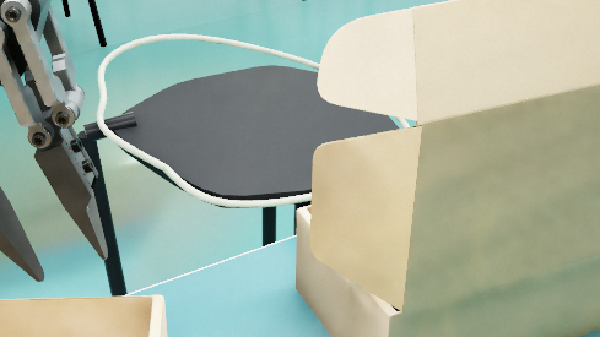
The brown cardboard box at column 560, row 129 to the surface at column 469, row 9, how far? A rough figure will do. Use a full sentence.

As the crow flies, the brown cardboard box at column 560, row 129 to the surface at column 469, row 9 is 8 cm.

Checking: how far is the brown cardboard box at column 560, row 129 from my camera right now? A rough figure will do. Use a full sentence.

From where the picture was taken, the brown cardboard box at column 560, row 129 is about 41 cm away.

Distance of the surface at column 27, row 226 from the lens? A rough figure will do. Use a full sentence.

In camera coordinates, the surface at column 27, row 226 has a depth of 189 cm.

Looking at this photo, what's the depth of the surface at column 339, row 264? A rough figure will do. Use a full sentence.

Seen from the camera, the surface at column 339, row 264 lies at a depth of 43 cm.

Which of these is closer to the viewer: the surface at column 145, row 222 or the surface at column 441, row 81? Use a full sentence.

The nearer to the camera, of the surface at column 145, row 222 and the surface at column 441, row 81, is the surface at column 441, row 81.

